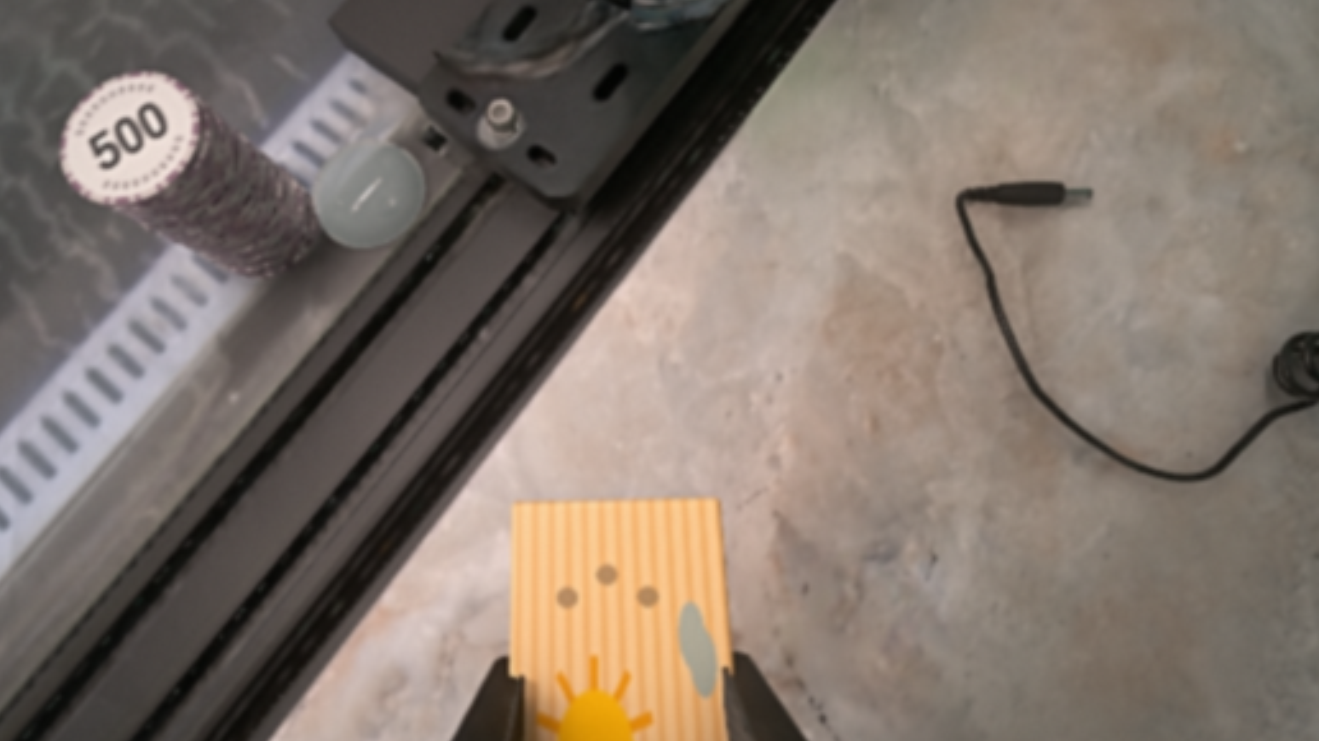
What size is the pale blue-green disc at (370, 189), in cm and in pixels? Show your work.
Physical span ≈ 4.0 cm
Endpoints: (327, 233), (407, 153)
Apparent span = √((407 - 327)² + (233 - 153)²) = 113 px
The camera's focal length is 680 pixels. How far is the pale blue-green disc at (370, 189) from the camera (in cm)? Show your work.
Distance = focal length × physical span / apparent span = 680 × 4.0 / 113 = 24.1 cm
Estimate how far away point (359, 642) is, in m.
0.22
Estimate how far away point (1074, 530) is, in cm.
20.8
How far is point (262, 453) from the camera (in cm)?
23.5
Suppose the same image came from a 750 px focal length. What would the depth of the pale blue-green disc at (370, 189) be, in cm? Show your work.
Distance = focal length × physical span / apparent span = 750 × 4.0 / 113 = 26.5 cm
